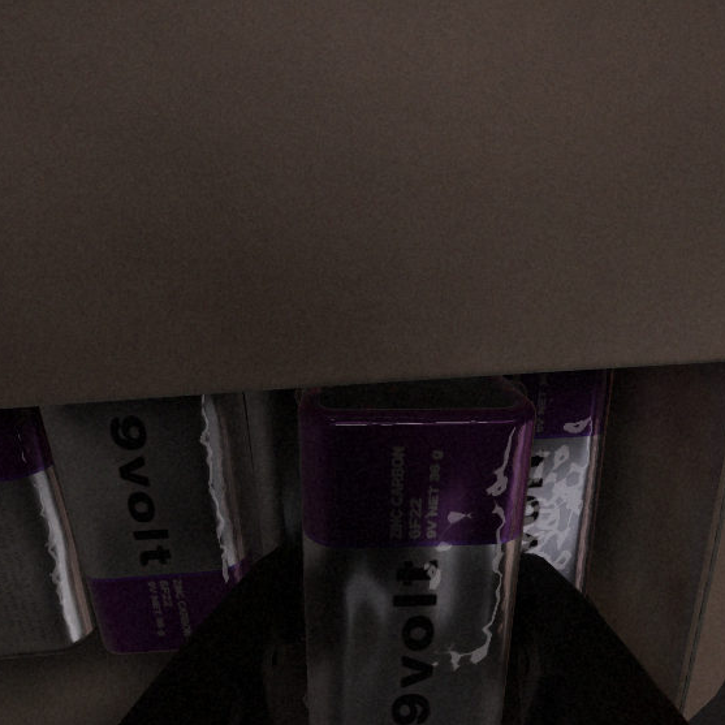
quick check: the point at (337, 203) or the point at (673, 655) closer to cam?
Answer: point at (337, 203)
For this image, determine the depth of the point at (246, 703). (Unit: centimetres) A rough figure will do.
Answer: 5
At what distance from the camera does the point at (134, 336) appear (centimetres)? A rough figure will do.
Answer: 4
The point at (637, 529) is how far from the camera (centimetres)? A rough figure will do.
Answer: 7
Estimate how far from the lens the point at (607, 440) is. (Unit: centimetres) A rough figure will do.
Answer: 7
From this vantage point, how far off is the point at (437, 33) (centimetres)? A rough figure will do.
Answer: 3
